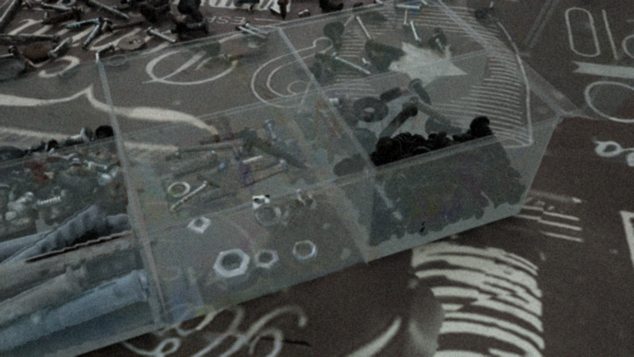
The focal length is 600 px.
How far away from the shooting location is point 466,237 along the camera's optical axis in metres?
0.192

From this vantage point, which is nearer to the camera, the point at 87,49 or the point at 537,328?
the point at 537,328

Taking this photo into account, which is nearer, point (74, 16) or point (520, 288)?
point (520, 288)

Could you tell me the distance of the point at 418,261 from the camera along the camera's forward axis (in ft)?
0.607

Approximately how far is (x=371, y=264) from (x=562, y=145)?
0.307 feet

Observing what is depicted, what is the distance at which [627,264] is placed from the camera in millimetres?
183

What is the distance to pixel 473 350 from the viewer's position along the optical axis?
0.533ft

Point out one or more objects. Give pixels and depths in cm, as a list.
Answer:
- dark screw [173,28]: 28.2 cm
- dark fastener [385,147]: 19.2 cm

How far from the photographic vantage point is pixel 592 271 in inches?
7.15

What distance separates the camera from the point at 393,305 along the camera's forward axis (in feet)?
0.569

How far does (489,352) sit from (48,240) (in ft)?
0.407

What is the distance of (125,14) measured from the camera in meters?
0.293

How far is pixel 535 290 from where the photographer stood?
0.580 ft

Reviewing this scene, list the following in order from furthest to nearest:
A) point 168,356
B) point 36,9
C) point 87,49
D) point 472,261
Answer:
1. point 36,9
2. point 87,49
3. point 472,261
4. point 168,356

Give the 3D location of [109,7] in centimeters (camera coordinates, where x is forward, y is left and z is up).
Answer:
(29.7, 10.3, 8.5)

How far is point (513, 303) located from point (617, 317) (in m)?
0.029

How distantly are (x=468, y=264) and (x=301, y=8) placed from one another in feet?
0.565

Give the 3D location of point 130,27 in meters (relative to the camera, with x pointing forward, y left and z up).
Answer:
(0.290, 0.091, 0.073)
